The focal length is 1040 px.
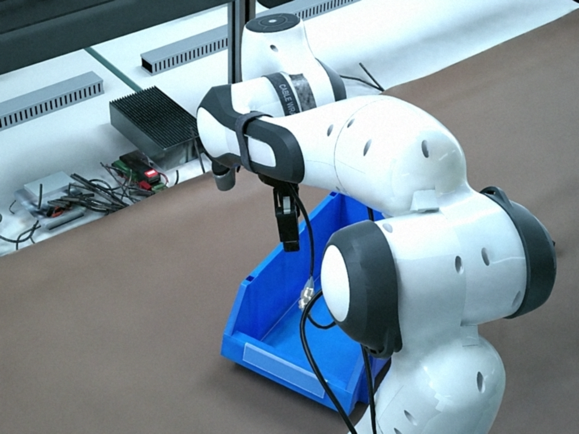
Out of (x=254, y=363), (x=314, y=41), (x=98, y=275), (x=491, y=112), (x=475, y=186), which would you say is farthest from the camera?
(x=314, y=41)

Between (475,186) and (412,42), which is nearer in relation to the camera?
(475,186)

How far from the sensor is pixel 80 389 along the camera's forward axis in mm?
1722

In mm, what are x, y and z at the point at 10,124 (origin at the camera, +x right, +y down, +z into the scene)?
(-625, -207, 2333)

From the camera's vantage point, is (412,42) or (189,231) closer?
(189,231)

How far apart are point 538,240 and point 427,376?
0.158 metres

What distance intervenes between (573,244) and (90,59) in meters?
1.262

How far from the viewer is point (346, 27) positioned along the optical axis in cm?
275.4

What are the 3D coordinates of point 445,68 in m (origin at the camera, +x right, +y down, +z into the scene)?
(0.377, -0.359, 2.519)

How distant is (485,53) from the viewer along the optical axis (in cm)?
258.2

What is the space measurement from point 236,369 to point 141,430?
20.0cm

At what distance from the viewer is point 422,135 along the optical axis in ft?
3.089

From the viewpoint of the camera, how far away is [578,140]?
2345 millimetres

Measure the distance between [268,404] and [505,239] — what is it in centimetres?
86.7

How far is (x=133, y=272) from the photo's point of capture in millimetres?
1953

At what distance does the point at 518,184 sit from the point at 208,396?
869 millimetres

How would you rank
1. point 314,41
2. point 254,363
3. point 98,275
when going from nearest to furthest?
point 254,363 < point 98,275 < point 314,41

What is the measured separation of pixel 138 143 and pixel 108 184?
17.4 cm

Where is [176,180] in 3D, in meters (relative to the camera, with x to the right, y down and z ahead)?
(-0.235, -0.076, 2.174)

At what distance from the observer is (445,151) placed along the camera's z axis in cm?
94.4

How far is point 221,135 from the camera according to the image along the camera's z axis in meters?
1.203

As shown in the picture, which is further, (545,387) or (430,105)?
(430,105)

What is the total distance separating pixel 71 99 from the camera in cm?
241.1
